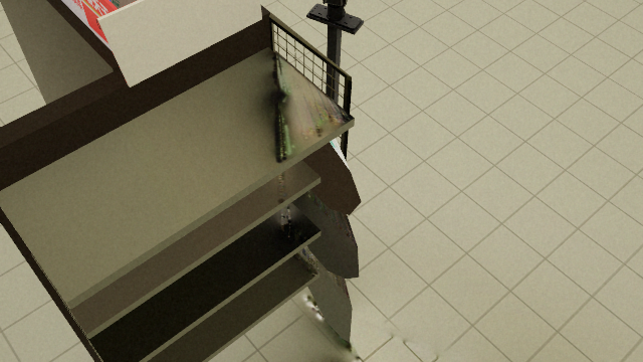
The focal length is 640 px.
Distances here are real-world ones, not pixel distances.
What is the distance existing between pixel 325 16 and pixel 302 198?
727 millimetres

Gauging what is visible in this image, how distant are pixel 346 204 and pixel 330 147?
25.2 cm

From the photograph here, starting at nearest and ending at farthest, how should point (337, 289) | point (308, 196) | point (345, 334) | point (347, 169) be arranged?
point (347, 169) → point (308, 196) → point (337, 289) → point (345, 334)

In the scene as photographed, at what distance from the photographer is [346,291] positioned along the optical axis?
2.82m

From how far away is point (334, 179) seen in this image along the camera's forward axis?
2.29 m

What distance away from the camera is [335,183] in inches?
90.58

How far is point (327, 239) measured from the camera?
103.88 inches

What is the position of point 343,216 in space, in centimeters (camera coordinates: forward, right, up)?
(246.5, 8.4, -13.8)

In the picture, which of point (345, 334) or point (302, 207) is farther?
point (345, 334)

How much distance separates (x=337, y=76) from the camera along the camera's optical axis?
269.0 centimetres

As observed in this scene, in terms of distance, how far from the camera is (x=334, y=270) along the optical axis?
2762 mm

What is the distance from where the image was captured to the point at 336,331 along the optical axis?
124.90 inches

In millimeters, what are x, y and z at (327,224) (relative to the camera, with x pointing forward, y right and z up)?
(2556, 22, -175)

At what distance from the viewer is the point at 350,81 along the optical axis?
6.654 feet

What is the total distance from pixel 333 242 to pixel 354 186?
475mm

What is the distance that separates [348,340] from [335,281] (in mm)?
418

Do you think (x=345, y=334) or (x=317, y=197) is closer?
(x=317, y=197)

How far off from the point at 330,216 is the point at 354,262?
0.21 meters

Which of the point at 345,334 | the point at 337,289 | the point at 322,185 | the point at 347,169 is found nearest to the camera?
the point at 347,169

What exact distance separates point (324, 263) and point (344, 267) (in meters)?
0.18

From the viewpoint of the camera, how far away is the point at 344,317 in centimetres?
297.3

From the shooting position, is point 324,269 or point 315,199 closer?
point 315,199

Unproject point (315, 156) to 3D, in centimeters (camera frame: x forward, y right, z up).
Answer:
(230.5, -2.0, 8.9)
